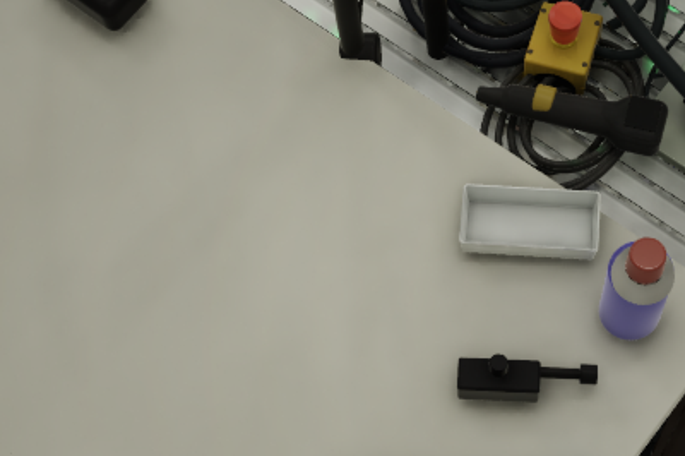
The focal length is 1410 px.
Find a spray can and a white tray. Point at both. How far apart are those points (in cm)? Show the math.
Spray can: at (641, 280), depth ≈ 115.9 cm
White tray: at (502, 215), depth ≈ 132.6 cm
Difference in the image plane ≈ 11.6 cm
Depth difference = 132.6 - 115.9 = 16.7 cm
Straight-line distance = sqrt(difference in the image plane^2 + depth difference^2) = sqrt(11.6^2 + 16.7^2) = 20.3 cm
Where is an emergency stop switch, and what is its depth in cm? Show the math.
Location: (569, 54)
Edges: (551, 76), (575, 5)
Apparent size = sqrt((575 - 551)^2 + (76 - 5)^2) = 75 px
Real size ≈ 7.7 cm
Depth = focal length * real size / apparent size = 1410 * 7.7 / 75 = 144.8 cm
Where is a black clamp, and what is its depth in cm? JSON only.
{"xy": [502, 379], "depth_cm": 123.7}
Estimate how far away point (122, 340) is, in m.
1.315
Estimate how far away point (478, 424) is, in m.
1.261
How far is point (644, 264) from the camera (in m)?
1.142
